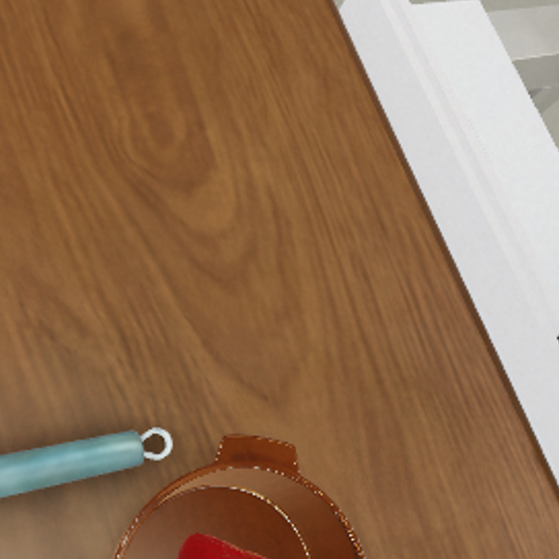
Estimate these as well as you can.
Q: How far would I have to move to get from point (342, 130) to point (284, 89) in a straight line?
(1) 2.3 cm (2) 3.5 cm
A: 2
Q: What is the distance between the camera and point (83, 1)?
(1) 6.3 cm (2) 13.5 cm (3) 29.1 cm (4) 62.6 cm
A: 3
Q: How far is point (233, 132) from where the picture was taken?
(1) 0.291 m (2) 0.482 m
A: 1
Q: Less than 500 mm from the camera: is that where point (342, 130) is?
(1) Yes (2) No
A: 1
